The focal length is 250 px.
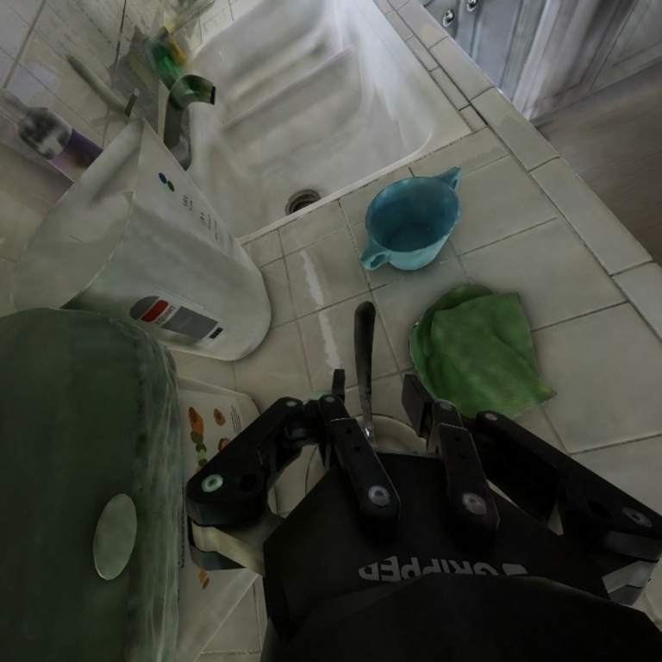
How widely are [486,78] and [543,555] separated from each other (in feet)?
1.797

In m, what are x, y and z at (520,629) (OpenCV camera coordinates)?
(0.023, 0.036, 0.030)

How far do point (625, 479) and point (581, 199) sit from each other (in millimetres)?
279

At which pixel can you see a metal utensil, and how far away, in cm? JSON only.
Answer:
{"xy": [363, 340], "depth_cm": 21.6}

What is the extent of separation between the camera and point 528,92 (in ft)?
3.614

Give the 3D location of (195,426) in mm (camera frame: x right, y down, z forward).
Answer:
(-115, 80, 209)

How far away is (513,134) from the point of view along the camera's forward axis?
0.323 metres

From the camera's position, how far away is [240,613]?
0.265m

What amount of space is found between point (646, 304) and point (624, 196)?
141.7cm

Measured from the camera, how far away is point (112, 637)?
0.108 m

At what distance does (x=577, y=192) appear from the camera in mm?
276

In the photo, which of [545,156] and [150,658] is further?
[545,156]

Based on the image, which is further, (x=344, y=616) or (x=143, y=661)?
(x=143, y=661)

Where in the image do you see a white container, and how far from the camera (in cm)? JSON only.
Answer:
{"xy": [102, 234], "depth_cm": 25.6}

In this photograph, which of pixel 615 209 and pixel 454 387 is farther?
pixel 615 209

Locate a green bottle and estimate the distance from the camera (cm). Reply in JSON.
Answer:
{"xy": [165, 72], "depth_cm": 64.6}

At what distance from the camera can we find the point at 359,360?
220 millimetres

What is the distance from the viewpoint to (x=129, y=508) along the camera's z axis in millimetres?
125

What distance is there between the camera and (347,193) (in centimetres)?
38.6

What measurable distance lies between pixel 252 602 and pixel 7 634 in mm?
249
